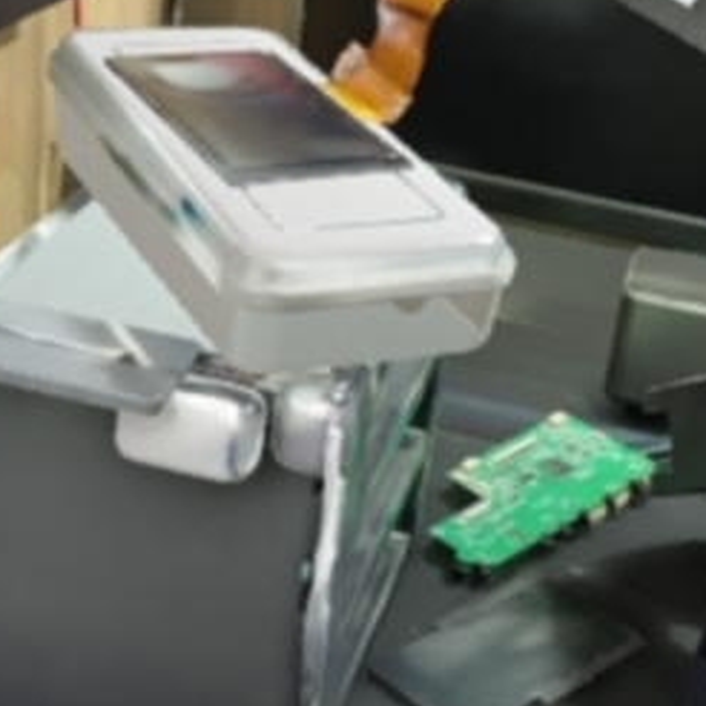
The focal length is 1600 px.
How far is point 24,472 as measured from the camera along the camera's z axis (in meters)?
0.468

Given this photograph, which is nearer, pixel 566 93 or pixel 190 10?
pixel 566 93

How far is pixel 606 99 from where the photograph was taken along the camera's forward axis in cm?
71.0

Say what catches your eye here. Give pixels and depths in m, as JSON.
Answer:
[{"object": "dark flat sheet", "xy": [552, 621], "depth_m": 0.615}, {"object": "green circuit board", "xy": [572, 480], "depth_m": 0.692}]

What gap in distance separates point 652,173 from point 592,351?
146mm

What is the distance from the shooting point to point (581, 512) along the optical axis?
2.199 ft

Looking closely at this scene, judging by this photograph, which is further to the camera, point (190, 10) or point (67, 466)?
point (190, 10)

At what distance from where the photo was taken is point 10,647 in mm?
499

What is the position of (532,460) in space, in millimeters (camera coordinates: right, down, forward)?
(79, 47, 703)

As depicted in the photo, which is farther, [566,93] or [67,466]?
[566,93]

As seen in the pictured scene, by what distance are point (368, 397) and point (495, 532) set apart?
0.679 feet

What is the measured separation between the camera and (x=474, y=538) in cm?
64.7

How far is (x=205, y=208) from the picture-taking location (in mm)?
442

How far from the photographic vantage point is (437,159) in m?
0.746

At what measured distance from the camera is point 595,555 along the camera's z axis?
666 millimetres

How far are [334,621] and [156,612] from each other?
53 millimetres

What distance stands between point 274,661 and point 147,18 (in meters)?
0.391

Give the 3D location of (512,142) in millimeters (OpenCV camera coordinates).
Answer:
(73, -97, 732)
